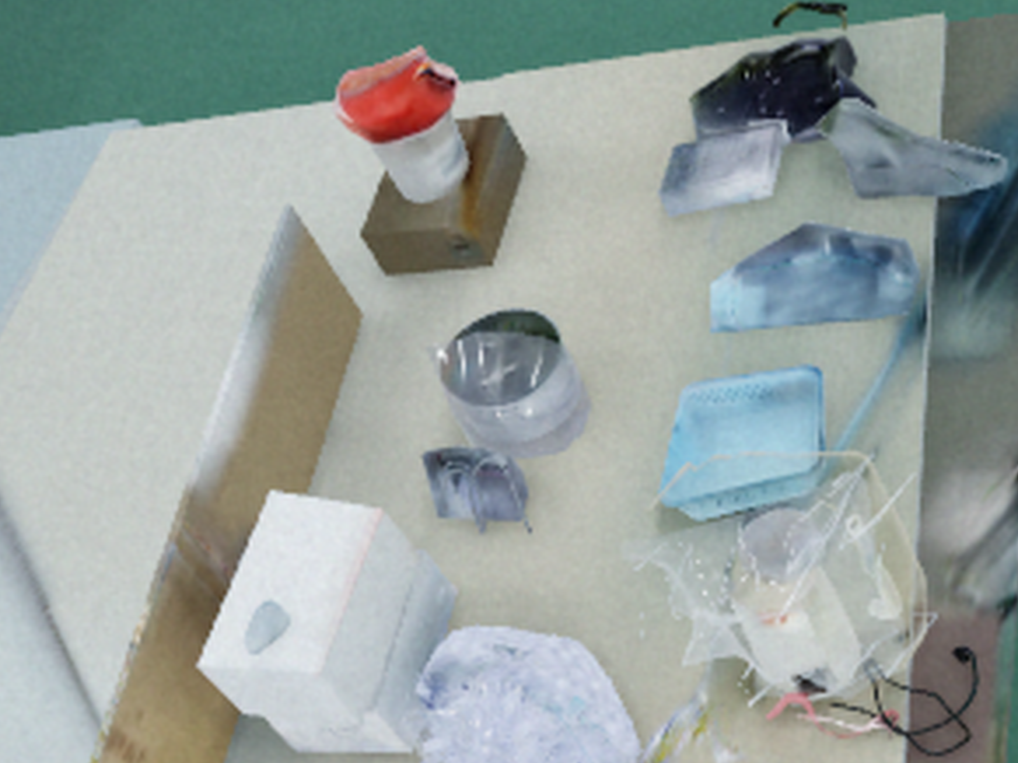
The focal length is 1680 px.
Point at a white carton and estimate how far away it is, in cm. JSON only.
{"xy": [334, 624], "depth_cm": 243.5}
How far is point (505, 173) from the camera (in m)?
3.309
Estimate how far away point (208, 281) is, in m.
3.571
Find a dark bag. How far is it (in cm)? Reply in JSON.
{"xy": [764, 92], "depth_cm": 310.6}
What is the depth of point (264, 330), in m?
2.968
